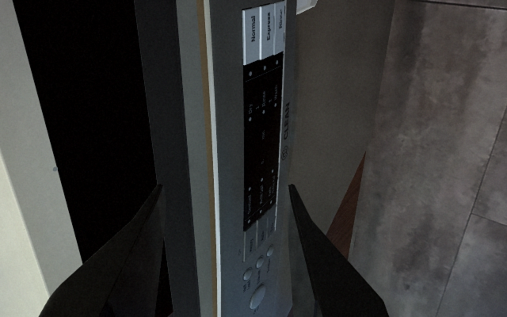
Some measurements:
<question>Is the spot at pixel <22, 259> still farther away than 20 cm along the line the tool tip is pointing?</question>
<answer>No</answer>
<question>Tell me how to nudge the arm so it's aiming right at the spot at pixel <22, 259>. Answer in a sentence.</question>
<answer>Shift 19.0 cm left and 14.0 cm down.</answer>
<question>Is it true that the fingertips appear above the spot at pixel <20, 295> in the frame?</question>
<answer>Yes.</answer>
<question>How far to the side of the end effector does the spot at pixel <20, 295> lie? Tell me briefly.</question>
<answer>Looks like 22.8 cm left.</answer>
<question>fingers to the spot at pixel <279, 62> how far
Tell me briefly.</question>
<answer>Looks like 10.9 cm.</answer>
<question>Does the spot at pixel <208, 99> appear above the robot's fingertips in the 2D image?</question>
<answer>Yes.</answer>
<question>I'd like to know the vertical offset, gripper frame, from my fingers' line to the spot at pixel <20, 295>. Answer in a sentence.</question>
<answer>Go 21.6 cm down.</answer>
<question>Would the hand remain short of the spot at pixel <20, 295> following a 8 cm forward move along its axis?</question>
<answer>Yes</answer>
